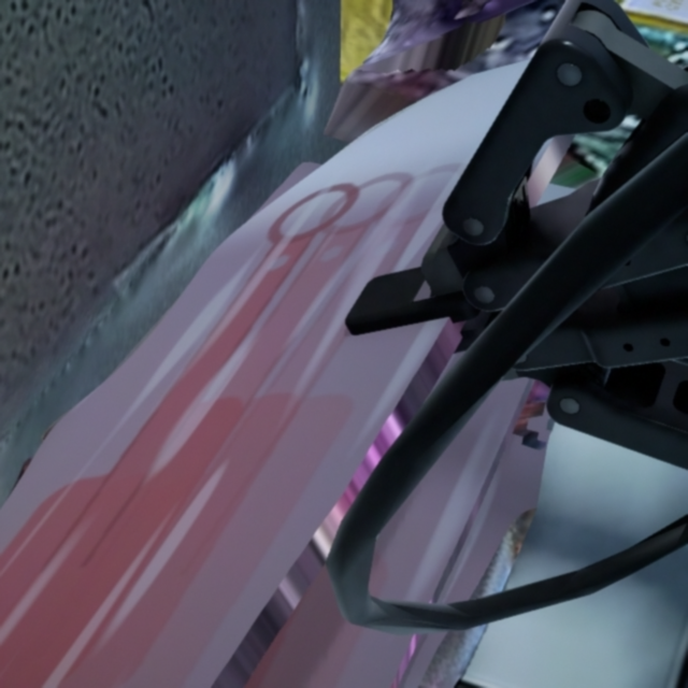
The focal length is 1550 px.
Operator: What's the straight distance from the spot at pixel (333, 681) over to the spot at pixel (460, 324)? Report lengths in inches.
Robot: 3.6 inches
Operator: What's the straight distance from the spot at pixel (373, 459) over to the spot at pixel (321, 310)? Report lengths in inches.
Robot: 3.2 inches
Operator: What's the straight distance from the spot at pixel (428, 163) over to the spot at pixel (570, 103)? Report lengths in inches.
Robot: 5.7 inches
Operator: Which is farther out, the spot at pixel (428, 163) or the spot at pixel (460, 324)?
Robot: the spot at pixel (428, 163)
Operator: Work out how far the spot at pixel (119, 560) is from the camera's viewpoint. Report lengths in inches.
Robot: 14.0 inches
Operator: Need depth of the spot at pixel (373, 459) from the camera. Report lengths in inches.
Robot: 13.6 inches
